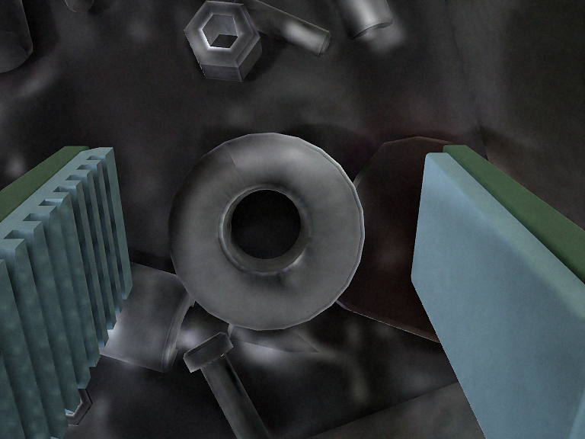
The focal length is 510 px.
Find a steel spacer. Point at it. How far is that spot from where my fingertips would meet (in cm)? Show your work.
Where the fingertips would meet: pixel (269, 220), depth ≈ 8.1 cm
Steel spacer: pixel (314, 273), depth ≈ 8.4 cm
Forward = object depth - fingertip depth = 8.4 - 8.1 = 0.3 cm
Right of the fingertips ≈ 0.7 cm
Down from the fingertips ≈ 0.9 cm
Total distance = sqrt(forward^2 + right^2 + down^2) = sqrt(0.3^2 + 0.7^2 + 0.9^2) = 1.2 cm
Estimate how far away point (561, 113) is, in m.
0.09
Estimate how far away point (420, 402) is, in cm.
10.0
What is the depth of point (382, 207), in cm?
9.4
